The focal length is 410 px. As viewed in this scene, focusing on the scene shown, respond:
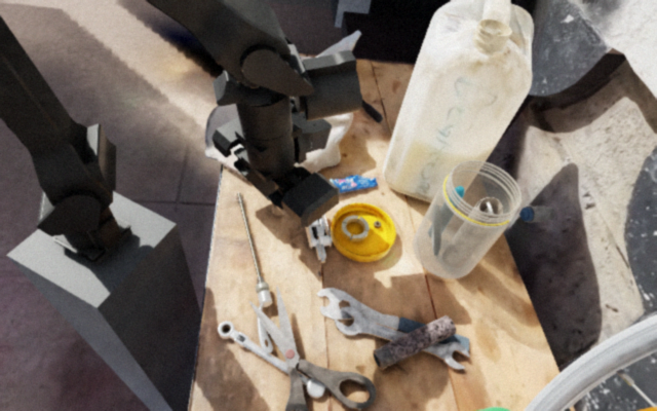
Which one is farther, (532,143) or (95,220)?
(532,143)

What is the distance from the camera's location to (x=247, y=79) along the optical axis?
1.183 feet

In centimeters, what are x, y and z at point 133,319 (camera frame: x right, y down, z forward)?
(-26.8, 15.6, 55.9)

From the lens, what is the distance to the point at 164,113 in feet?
6.768

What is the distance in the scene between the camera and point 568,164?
2.071ft

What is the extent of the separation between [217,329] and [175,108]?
1.871m

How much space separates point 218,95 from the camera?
1.306 feet

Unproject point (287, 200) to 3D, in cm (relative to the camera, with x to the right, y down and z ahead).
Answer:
(-4.6, -0.5, 46.5)

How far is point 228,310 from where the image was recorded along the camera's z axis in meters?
0.487

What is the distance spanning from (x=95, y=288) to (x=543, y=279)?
0.665 metres

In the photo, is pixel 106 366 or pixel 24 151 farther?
pixel 24 151

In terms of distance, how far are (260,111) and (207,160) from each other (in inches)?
62.54

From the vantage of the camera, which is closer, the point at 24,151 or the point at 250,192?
the point at 250,192

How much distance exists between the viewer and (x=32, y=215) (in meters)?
1.596

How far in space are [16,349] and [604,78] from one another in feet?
5.522

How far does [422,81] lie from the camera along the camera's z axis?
49.0 cm

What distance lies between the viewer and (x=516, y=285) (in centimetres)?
56.4

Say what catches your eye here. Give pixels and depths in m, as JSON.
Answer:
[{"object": "silver ratchet wrench", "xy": [239, 337], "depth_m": 0.462}, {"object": "silver bicycle wheel", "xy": [600, 357], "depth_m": 0.269}, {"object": "yellow jar lid", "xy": [368, 250], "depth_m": 0.564}, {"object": "scissors", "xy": [335, 380], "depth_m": 0.439}, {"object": "flat wrench", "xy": [383, 319], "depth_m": 0.503}, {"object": "clear open jar", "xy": [458, 233], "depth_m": 0.478}]
